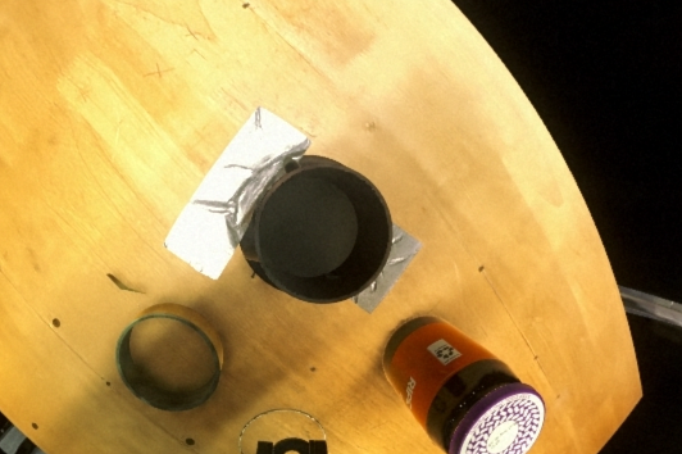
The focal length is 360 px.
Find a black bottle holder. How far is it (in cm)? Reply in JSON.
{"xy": [332, 243], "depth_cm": 26.3}
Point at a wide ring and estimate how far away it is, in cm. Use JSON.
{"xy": [136, 381], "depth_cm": 25.9}
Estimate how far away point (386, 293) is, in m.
0.28
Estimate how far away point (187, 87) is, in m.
0.23
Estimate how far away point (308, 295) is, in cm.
20.7
